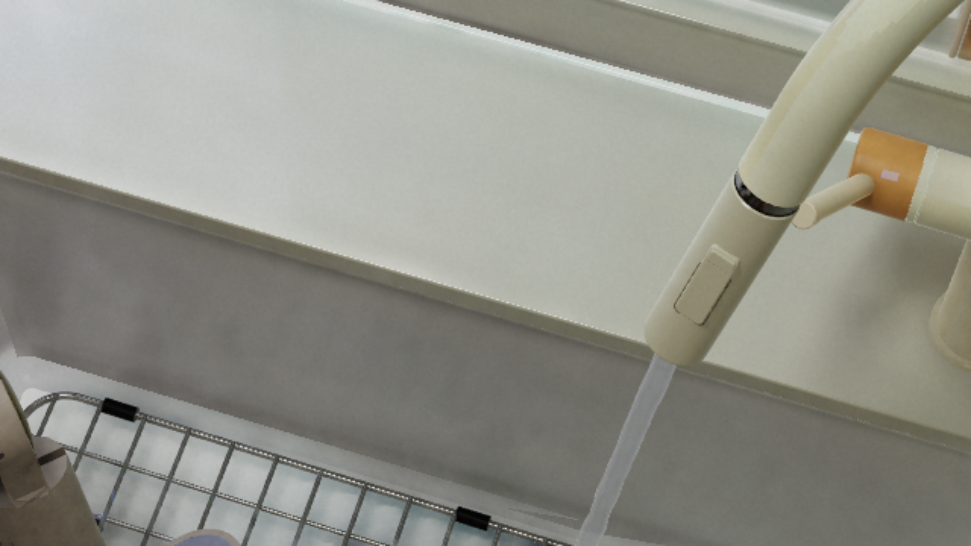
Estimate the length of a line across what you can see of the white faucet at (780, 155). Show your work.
Actual span ~ 2.7 cm
Endpoints: (754, 136), (816, 181)
Span in pixels = sqrt((816 - 754)**2 + (181 - 136)**2) = 77 px
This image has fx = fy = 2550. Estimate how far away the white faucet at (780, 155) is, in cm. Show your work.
Distance = focal length * actual span / span in pixels = 2550 * 2.7 / 77 = 89.4 cm
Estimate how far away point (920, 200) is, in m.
1.173
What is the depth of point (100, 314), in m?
1.453
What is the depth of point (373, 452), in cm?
149.8
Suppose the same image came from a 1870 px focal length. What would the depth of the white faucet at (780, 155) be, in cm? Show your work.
Distance = focal length * actual span / span in pixels = 1870 * 2.7 / 77 = 65.6 cm
